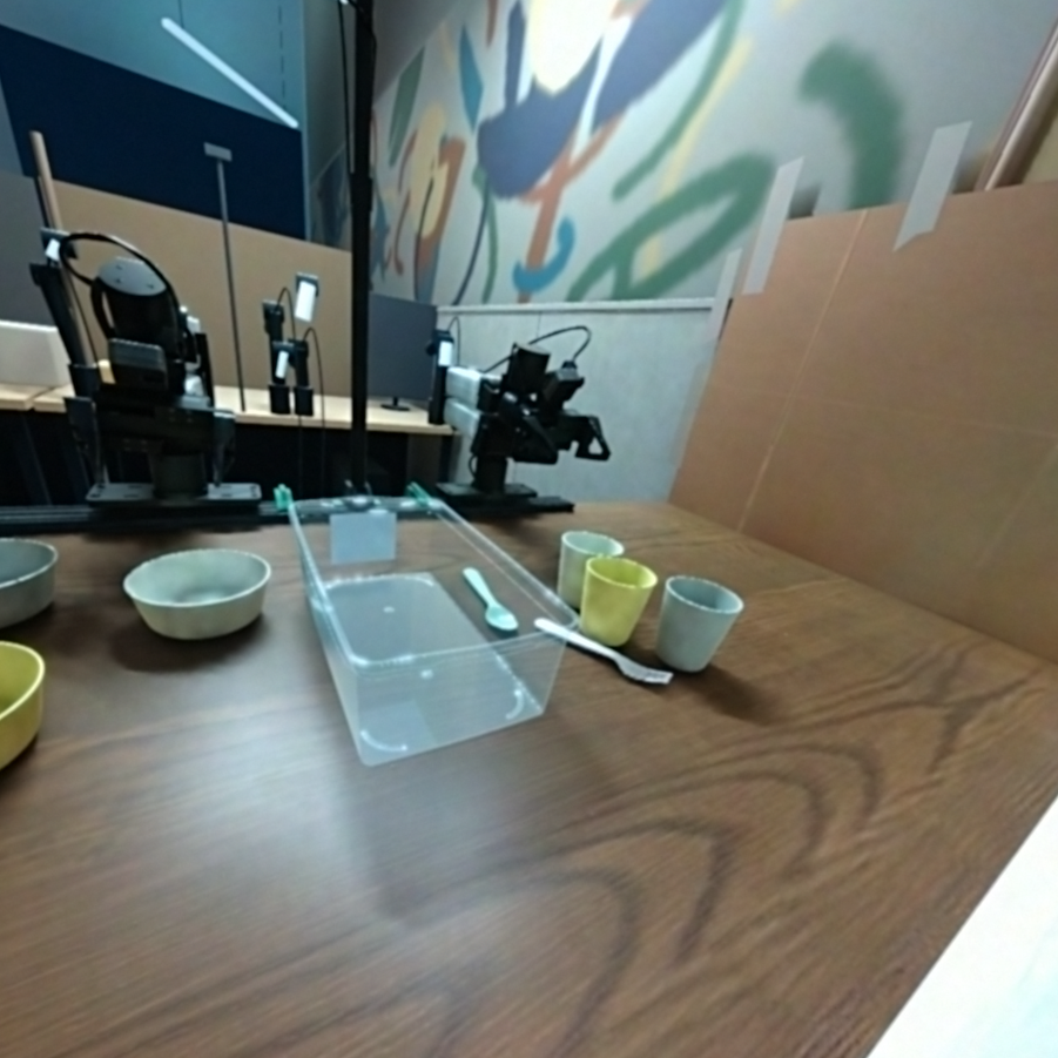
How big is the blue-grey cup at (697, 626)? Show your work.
Real span ≈ 10.3 cm
Opposite edges: (688, 670), (707, 581)
Apparent span = sqrt((707 - 688)^2 + (670 - 581)^2) = 91 px
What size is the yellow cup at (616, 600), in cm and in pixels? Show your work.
Real span ≈ 10.4 cm
Opposite edges: (609, 645), (623, 559)
Apparent span = sqrt((623 - 609)^2 + (645 - 559)^2) = 87 px
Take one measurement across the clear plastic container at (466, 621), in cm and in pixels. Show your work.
Real span ≈ 19.4 cm
Opposite edges: (320, 639), (530, 574)
Apparent span = sqrt((530 - 320)^2 + (639 - 574)^2) = 220 px
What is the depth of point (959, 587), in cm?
71.2
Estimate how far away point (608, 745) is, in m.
0.375
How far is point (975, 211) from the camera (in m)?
0.661
